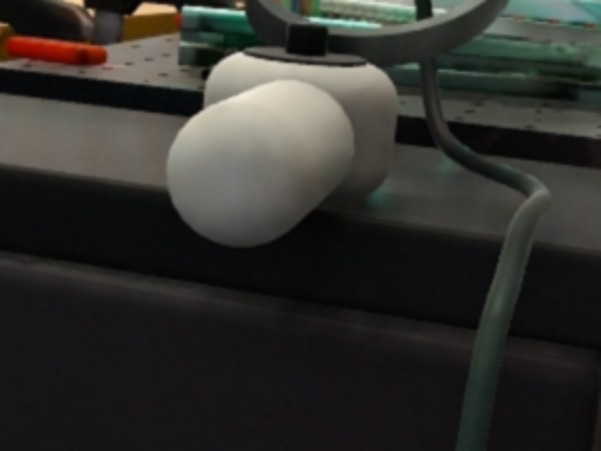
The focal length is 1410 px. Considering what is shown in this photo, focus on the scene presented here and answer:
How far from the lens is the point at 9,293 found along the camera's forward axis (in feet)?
1.334

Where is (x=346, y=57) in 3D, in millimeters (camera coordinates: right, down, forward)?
(13, -49, 410)

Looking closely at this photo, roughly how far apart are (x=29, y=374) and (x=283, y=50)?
0.120 metres

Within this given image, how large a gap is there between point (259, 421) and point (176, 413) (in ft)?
0.080

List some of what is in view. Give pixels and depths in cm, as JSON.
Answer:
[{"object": "controller", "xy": [311, 79], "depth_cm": 38.6}]

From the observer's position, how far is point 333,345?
15.04 inches

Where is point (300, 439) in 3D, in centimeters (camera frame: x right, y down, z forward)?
(0.0, 5.9, 38.9)

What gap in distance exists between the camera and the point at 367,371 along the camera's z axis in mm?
381

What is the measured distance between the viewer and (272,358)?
388 mm

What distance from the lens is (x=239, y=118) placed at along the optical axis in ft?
1.069

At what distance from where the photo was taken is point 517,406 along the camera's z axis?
371 mm

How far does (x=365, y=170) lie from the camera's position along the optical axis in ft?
1.296

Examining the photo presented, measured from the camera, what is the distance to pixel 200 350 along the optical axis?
393mm

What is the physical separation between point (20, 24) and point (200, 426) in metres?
0.262
